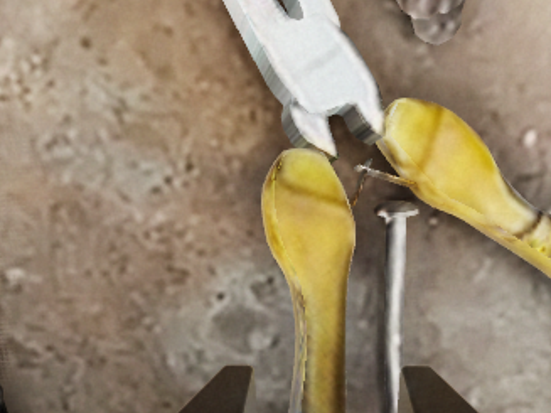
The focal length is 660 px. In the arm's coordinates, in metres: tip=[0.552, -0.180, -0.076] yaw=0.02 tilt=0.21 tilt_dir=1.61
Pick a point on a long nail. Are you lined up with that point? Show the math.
Long nail: at (393, 231)
Where the gripper would land: (326, 384)
Offset right in the picture ≈ 0.012 m
Offset up in the picture ≈ 0.020 m
Picture right, in the arm's axes = (cos(yaw), sin(yaw)) = (cos(0.02), sin(0.02)) = (1.000, 0.020)
Picture up, in the arm's axes = (-sin(yaw), cos(yaw)) = (-0.020, 1.000)
Move = offset right × picture right + offset up × picture up = 0.012 × (1.000, 0.020) + 0.020 × (-0.020, 1.000) = (0.012, 0.020) m
Target = tip + move = (0.552, -0.180) + (0.012, 0.020) = (0.564, -0.160) m
Length of the move = √(0.012² + 0.020²) = 0.023 m
Lined up (within 0.02 m)? 0.023 ≥ 0.02, so no
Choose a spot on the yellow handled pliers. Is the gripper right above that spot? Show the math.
Yellow handled pliers: at (457, 155)
Where the gripper would land: (326, 384)
Offset right in the picture ≈ 0.022 m
Offset up in the picture ≈ 0.034 m
Picture right, in the arm's axes = (cos(yaw), sin(yaw)) = (cos(0.02), sin(0.02)) = (1.000, 0.020)
Picture up, in the arm's axes = (-sin(yaw), cos(yaw)) = (-0.020, 1.000)
Move = offset right × picture right + offset up × picture up = 0.022 × (1.000, 0.020) + 0.034 × (-0.020, 1.000) = (0.021, 0.034) m
Target = tip + move = (0.552, -0.180) + (0.021, 0.034) = (0.573, -0.146) m
Length of the move = √(0.021² + 0.034²) = 0.040 m
Lined up (within 0.02 m)? 0.040 ≥ 0.02, so no
